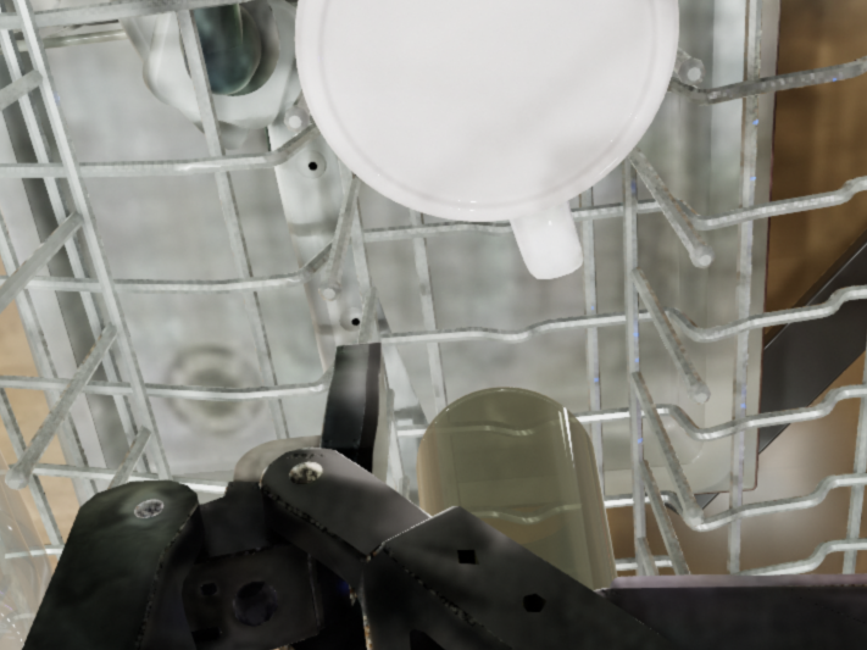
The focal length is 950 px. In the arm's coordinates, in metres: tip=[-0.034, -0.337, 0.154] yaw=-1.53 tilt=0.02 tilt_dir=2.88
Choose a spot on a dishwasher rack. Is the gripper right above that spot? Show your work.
Dishwasher rack: pixel (212, 9)
Going straight down, the gripper lands at: (549, 148)
Offset right in the image ≈ -0.100 m
Offset up in the image ≈ 0.043 m
Image right, in the arm's axes = (cos(yaw), sin(yaw)) = (cos(-1.53), sin(-1.53)) = (0.041, -0.999)
Image up, in the arm's axes = (-sin(yaw), cos(yaw)) = (0.999, 0.041)
Move = offset right × image right + offset up × image up = -0.100 × (0.041, -0.999) + 0.043 × (0.999, 0.041) = (0.039, 0.102) m
Goal = tip + move = (-0.034, -0.337) + (0.039, 0.102) = (0.005, -0.235) m
Length of the move = √(0.039² + 0.102²) = 0.109 m
Lined up (within 0.02 m)? 0.109 ≥ 0.02, so no
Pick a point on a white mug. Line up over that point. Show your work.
White mug: pixel (401, 33)
Going straight down, the gripper lands at: (549, 148)
Offset right in the image ≈ -0.040 m
Offset up in the image ≈ 0.049 m
Image right, in the arm's axes = (cos(yaw), sin(yaw)) = (cos(-1.53), sin(-1.53)) = (0.041, -0.999)
Image up, in the arm's axes = (-sin(yaw), cos(yaw)) = (0.999, 0.041)
Move = offset right × image right + offset up × image up = -0.040 × (0.041, -0.999) + 0.049 × (0.999, 0.041) = (0.047, 0.042) m
Goal = tip + move = (-0.034, -0.337) + (0.047, 0.042) = (0.013, -0.295) m
Length of the move = √(0.047² + 0.042²) = 0.063 m
Lined up to begin with (within 0.02 m)? 0.063 ≥ 0.02, so no
